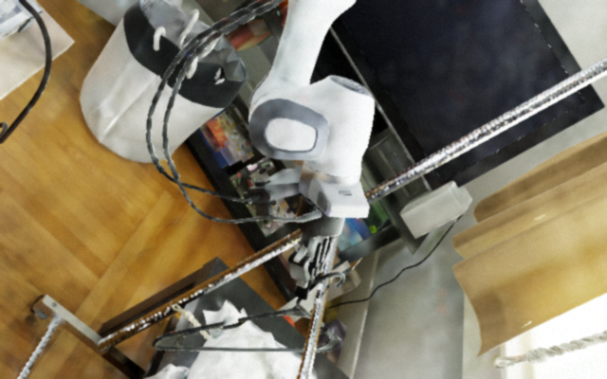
**Could you figure out which of the tan window curtain at column 545, row 225 and the black hanger at column 168, row 344 is farther away?
a: the black hanger b: the tan window curtain**
b

**Could you figure out which of the metal clothes rack at column 64, row 316 and the white cord at column 543, row 354 is farther away?
a: the white cord b: the metal clothes rack**
b

**Could you figure out which of the surface at column 312, row 54 and the surface at column 179, row 129 is farther away?
a: the surface at column 312, row 54 b: the surface at column 179, row 129**
b

**Could you figure out which of the surface at column 208, row 172 and the surface at column 57, row 113 is farther away?
a: the surface at column 208, row 172 b: the surface at column 57, row 113**
a

**How far does the surface at column 51, row 135 lie from the point of view of this shot?
a: 0.93 meters b: 1.98 meters c: 0.20 meters d: 0.43 meters**
b

**Give me the range from the camera to the surface at column 510, row 309.
a: 0.98 meters b: 1.85 meters c: 0.28 meters d: 0.52 meters**
b

